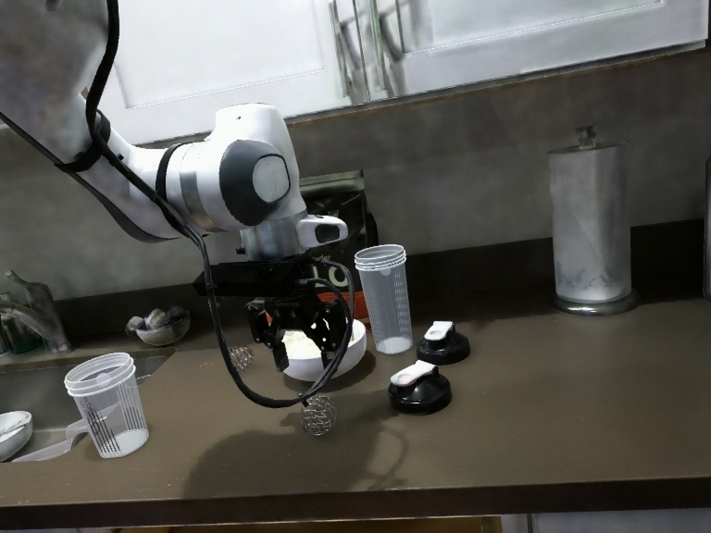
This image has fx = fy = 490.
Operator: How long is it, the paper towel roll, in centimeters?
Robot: around 29cm
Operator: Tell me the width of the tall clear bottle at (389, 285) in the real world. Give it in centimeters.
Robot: around 8cm
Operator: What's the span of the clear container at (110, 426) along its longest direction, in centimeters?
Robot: around 16cm
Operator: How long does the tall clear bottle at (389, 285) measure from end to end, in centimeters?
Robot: around 20cm
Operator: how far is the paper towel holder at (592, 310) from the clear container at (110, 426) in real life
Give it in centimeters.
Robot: around 83cm
